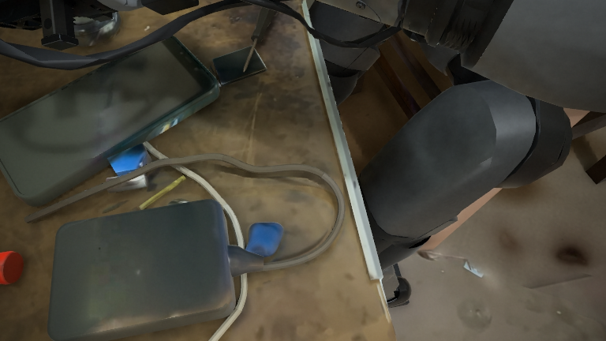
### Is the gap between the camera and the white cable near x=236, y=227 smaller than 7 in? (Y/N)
N

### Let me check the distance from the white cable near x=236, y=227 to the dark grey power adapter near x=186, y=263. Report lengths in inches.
about 1.8 in

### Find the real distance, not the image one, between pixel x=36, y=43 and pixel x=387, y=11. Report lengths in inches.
about 13.6 in

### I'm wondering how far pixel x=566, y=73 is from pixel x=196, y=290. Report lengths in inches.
about 8.2 in

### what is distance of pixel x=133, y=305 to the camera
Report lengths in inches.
about 9.5 in

